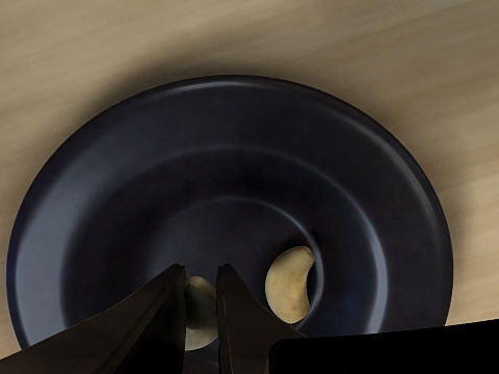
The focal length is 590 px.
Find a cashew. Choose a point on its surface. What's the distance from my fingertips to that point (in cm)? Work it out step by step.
Where the fingertips would meet: pixel (200, 278), depth ≈ 12.5 cm
Cashew: pixel (287, 308), depth ≈ 14.8 cm
Ahead = object depth − fingertip depth = 14.8 − 12.5 = 2.3 cm
Right of the fingertips ≈ 2.1 cm
Down from the fingertips ≈ 1.1 cm
Distance = √(ahead² + right² + down²) = √(2.3² + 2.1² + 1.1²) = 3.3 cm
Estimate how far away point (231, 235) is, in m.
0.152
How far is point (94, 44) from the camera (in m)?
0.144
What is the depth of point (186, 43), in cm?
14.4
